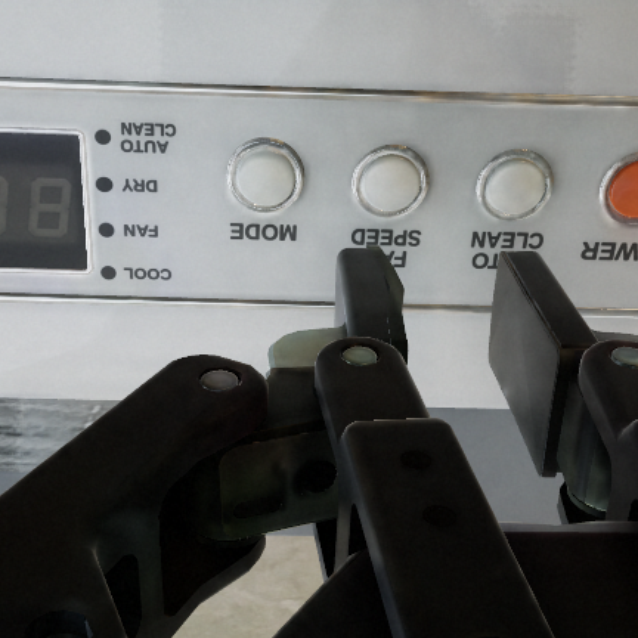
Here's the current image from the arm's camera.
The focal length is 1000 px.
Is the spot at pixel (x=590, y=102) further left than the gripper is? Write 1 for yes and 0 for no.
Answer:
0
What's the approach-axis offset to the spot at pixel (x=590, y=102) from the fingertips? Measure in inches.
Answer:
1.4 inches
